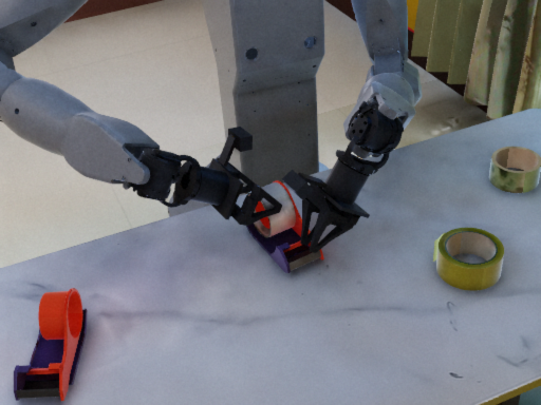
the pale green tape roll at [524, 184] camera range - 136 cm
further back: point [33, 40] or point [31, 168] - point [31, 168]
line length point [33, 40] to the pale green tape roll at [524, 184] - 94 cm
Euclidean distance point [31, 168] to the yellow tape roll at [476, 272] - 221 cm
